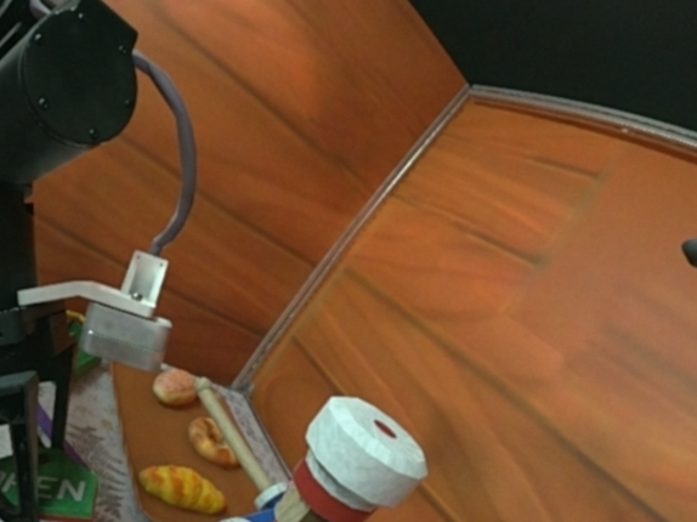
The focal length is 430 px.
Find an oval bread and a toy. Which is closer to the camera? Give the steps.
Oval bread: pixel (173, 380), depth: about 66.8 cm
Toy: pixel (332, 477), depth: about 22.5 cm
Compare the depths: 22.5 < 66.8
Closer to the camera: toy
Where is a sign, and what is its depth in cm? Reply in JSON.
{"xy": [73, 499], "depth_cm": 15.3}
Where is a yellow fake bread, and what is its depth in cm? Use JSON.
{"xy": [186, 493], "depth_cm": 48.0}
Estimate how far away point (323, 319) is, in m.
0.957
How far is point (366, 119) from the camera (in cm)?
86.5
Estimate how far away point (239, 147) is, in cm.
74.9
